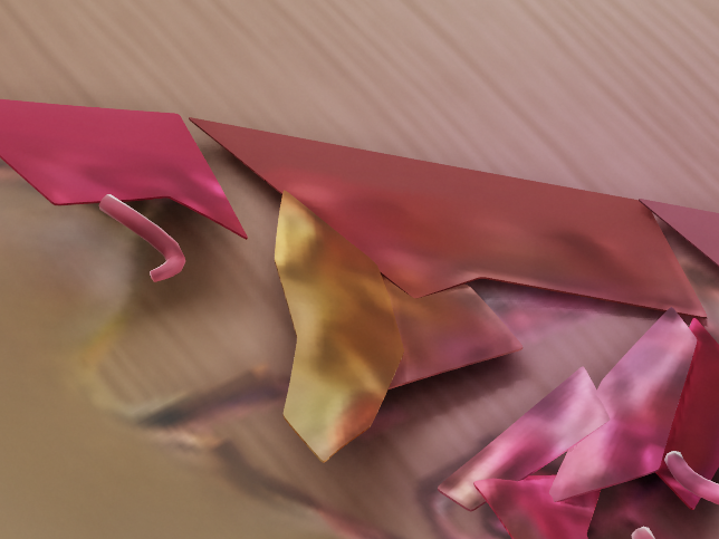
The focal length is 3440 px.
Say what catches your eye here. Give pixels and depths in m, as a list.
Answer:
- dark crimson scrap [693,416]: 0.773 m
- golden-yellow scrap [331,309]: 0.785 m
- dusky red scrap [425,251]: 0.807 m

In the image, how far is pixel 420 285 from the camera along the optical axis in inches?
31.52

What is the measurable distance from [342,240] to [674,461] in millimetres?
104

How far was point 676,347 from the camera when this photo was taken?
2.580 ft

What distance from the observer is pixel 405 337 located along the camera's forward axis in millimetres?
788

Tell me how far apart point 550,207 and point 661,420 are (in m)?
0.07

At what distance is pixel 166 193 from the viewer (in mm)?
802

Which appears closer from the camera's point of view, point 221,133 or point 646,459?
point 646,459

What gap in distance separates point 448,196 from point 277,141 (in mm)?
45

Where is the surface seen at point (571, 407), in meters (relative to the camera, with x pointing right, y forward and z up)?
(0.047, 0.765, -0.031)

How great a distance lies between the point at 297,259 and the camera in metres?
0.80

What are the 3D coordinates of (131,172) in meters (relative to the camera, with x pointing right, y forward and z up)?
(-0.054, 0.806, 0.023)

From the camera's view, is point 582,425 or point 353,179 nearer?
point 582,425

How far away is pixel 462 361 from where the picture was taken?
0.78m

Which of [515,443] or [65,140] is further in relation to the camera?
[65,140]

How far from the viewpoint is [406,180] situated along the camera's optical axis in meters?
0.82

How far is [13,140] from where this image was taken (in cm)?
80.5

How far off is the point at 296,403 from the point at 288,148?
3.53 inches
